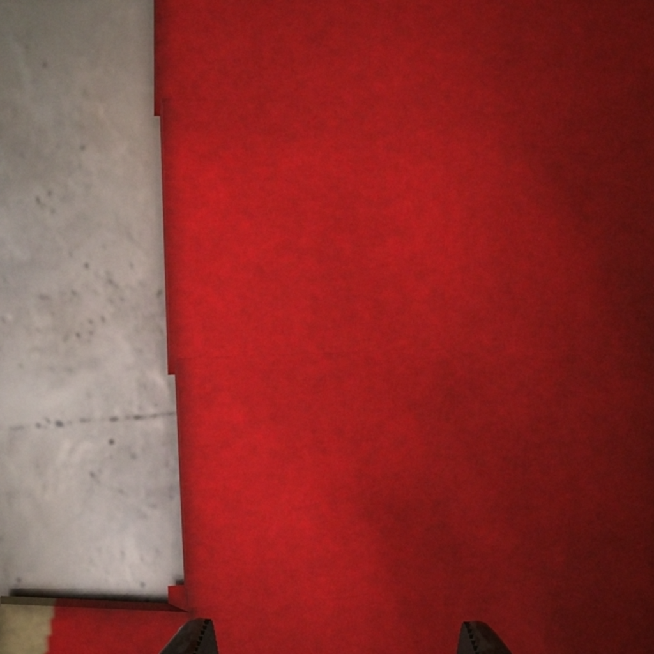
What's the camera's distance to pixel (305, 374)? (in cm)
Pixel (305, 374) sits about 16.1 centimeters away.
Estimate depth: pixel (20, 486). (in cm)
16.1 centimeters or so.
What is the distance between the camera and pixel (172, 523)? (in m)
Roughly 0.164 meters from the viewpoint.
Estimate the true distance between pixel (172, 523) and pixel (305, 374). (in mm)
My estimate is 57 millimeters.
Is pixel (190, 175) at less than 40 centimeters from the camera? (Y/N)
Y.
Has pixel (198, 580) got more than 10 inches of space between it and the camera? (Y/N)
N.
